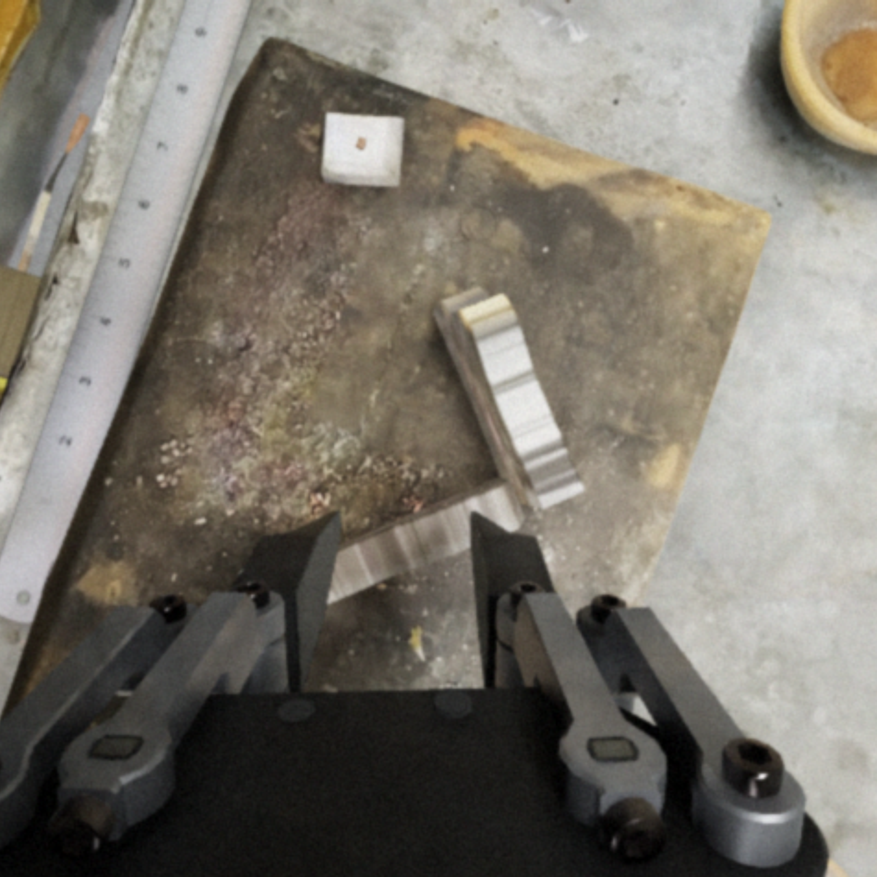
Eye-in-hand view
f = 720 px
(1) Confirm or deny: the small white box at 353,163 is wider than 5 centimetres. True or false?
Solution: False
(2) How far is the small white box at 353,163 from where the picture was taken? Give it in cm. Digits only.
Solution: 26.9
